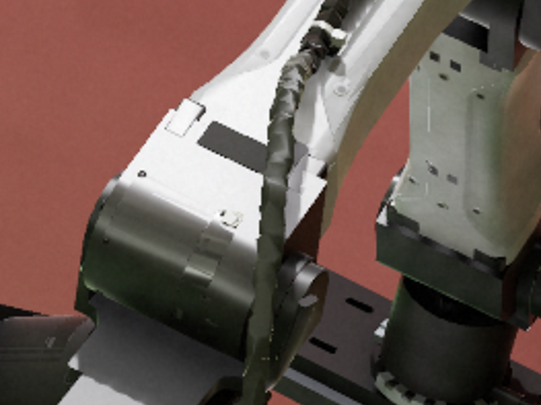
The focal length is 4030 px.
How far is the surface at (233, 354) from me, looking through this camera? 4.8 feet
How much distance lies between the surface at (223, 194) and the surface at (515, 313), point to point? 1.5 feet
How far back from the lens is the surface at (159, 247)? 4.8 feet
